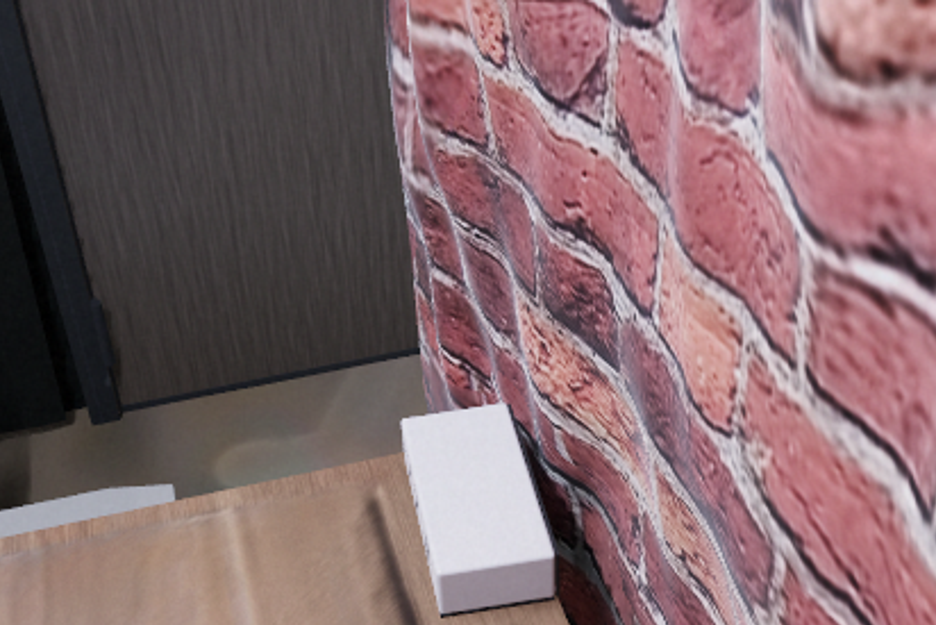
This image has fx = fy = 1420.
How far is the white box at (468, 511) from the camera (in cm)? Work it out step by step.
Actual size: about 7.7 cm
Opposite edges: (420, 522), (540, 495)
Size in pixels = sqrt((540 - 420)^2 + (522 - 495)^2) = 123 px
Distance from the camera = focal length * actual size / size in pixels = 1420 * 7.7 / 123 = 88.9 cm
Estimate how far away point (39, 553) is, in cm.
94.9
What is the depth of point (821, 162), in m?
0.44
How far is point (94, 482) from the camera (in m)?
2.26
